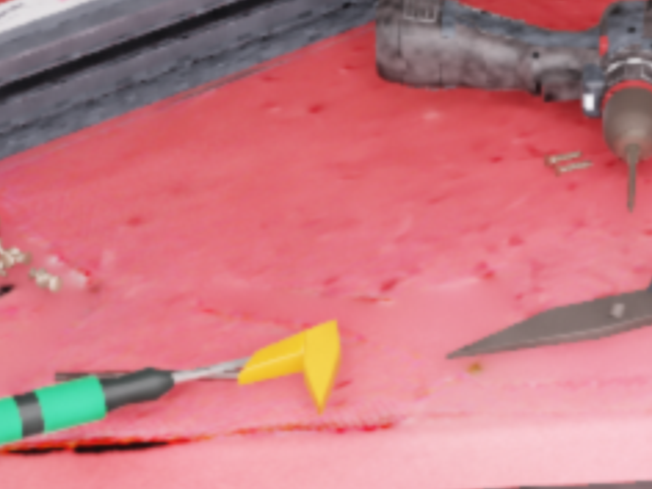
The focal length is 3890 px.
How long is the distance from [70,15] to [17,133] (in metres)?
0.078

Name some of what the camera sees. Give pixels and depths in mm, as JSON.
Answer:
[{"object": "green black screwdriver", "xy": [34, 415], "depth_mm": 2041}]

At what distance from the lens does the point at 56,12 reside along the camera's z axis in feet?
7.607

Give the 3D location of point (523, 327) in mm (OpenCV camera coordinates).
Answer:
(107, 45, 2113)

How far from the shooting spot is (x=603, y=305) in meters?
2.127

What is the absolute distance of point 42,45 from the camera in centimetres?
229.7

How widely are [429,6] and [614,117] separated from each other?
0.158m

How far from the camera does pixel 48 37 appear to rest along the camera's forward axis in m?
2.305

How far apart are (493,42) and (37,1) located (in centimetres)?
27.4

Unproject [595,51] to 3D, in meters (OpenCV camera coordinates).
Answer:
(0.159, -0.114, 2.293)

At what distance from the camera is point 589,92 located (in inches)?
89.49

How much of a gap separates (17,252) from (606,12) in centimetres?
39.2

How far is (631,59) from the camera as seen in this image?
7.459 ft

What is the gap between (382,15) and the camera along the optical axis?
2331 mm

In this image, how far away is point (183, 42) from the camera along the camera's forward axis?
7.766 ft
